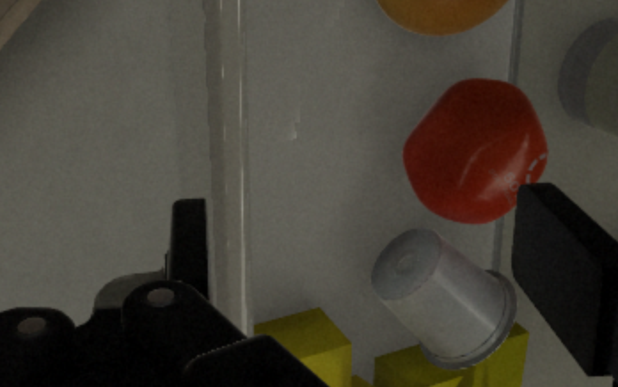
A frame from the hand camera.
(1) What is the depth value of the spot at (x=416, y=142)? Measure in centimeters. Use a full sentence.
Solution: Along the camera's viewing axis, the spot at (x=416, y=142) is 31.2 centimeters out.
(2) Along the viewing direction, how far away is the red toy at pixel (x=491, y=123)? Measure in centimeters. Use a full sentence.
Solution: The distance from the camera to the red toy at pixel (x=491, y=123) is 30.4 centimeters.
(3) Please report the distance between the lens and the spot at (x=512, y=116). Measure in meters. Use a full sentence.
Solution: The spot at (x=512, y=116) appears at a camera distance of 0.304 meters.
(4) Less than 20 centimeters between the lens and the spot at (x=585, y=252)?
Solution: yes
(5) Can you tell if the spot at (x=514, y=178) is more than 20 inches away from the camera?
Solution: no
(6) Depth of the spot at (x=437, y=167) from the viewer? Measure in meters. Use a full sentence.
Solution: Relative to the camera, the spot at (x=437, y=167) sits at a depth of 0.307 meters.
